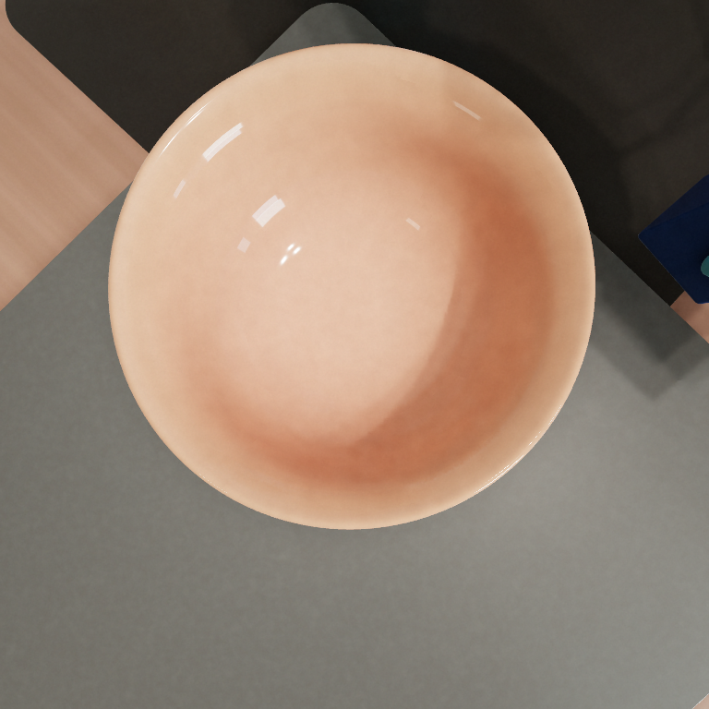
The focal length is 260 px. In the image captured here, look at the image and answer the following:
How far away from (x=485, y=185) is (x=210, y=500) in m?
0.138

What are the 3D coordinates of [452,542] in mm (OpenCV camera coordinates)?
(37, 71, 97)

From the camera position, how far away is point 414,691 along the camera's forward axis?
0.318 ft

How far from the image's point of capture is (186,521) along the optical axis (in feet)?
0.330

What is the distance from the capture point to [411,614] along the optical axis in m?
0.097

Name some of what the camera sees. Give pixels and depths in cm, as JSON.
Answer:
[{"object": "orange bowl", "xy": [416, 284], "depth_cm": 8.9}]

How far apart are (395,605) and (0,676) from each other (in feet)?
0.523

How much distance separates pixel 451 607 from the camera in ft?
0.318

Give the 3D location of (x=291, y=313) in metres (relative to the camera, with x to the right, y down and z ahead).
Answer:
(-0.022, -0.015, 0.091)

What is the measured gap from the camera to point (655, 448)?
0.096 metres

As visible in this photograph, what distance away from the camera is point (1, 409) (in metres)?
0.103

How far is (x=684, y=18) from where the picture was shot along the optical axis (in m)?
0.101

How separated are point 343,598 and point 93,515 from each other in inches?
4.08

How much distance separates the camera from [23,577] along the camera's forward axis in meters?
0.102

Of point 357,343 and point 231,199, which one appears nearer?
point 231,199

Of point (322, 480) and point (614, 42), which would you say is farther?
point (614, 42)

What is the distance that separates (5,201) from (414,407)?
0.188 m

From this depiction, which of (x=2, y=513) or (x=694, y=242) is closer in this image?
(x=694, y=242)
